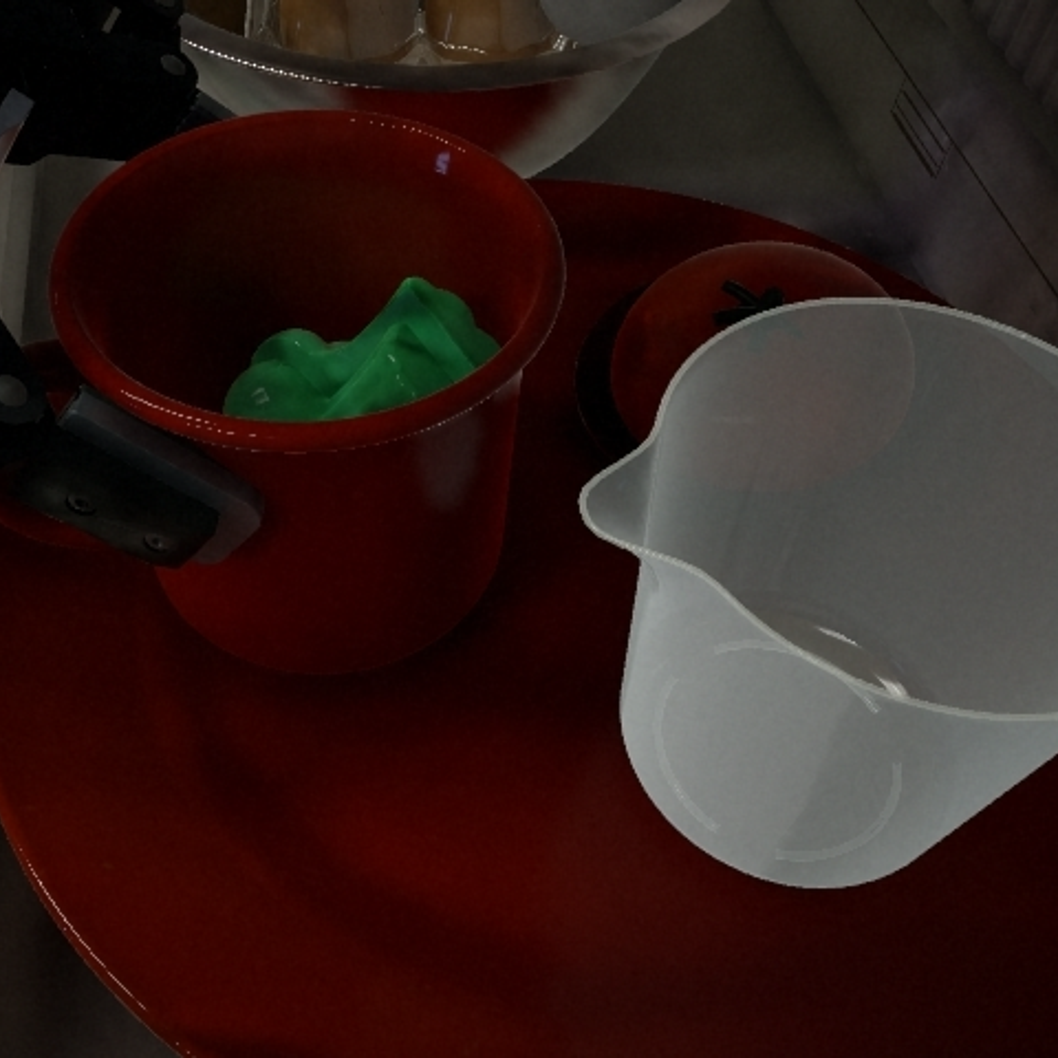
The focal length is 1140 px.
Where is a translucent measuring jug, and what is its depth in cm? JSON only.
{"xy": [957, 474], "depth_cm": 21.3}
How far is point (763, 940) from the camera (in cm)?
21.2
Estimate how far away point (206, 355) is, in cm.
25.9
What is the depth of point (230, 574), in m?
0.215
